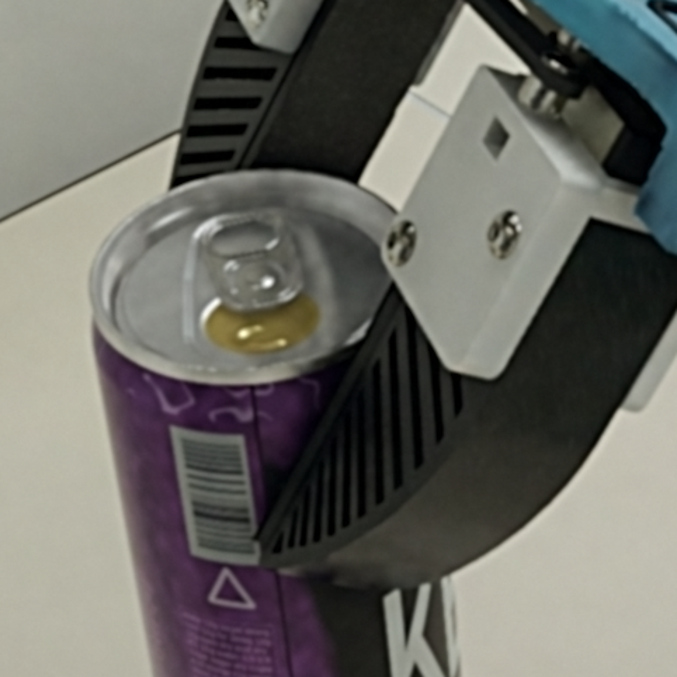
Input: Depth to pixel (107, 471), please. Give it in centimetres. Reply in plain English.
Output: From the viewpoint of this photo, pixel (107, 471) is 72 cm away.
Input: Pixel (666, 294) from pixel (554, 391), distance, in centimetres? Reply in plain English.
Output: Measured point to point, pixel (666, 294) and pixel (554, 391) are 2 cm apart.
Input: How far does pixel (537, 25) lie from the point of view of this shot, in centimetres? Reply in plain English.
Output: Along the camera's viewing axis, pixel (537, 25) is 39 cm out.
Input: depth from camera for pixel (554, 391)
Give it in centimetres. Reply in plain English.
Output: Relative to the camera, pixel (554, 391) sits at a depth of 39 cm.
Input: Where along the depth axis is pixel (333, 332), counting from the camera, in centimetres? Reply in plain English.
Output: Relative to the camera, pixel (333, 332) sits at a depth of 43 cm.
